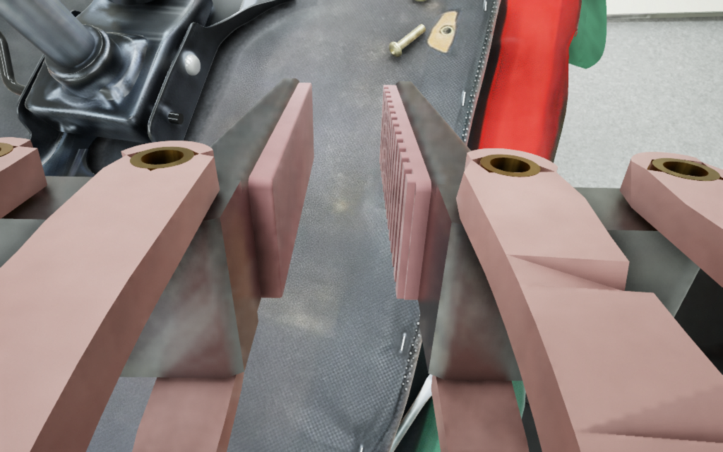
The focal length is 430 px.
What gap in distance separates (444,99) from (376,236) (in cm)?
10.3

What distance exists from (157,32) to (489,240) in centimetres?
30.8

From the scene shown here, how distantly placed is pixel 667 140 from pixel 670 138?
0.011m

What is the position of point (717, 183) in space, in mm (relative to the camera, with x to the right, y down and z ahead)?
(35, -4, 42)

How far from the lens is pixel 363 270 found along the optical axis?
255 mm

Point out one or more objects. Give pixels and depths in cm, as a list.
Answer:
- gold bolt (405, 40): 30.1 cm

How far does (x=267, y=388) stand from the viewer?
23.5 cm

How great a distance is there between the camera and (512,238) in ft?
0.104

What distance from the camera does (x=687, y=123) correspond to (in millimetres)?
1227

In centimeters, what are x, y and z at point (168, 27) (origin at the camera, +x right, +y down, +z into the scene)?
(-12.6, -12.9, 27.9)

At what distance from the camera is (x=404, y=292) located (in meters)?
0.063

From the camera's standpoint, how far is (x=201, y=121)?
0.300m

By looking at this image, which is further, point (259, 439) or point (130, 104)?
point (130, 104)

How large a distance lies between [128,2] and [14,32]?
14.3cm

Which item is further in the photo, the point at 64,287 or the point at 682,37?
the point at 682,37

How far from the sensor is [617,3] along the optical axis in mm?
1378

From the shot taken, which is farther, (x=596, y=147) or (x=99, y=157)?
(x=596, y=147)

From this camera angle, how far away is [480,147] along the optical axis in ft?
1.126
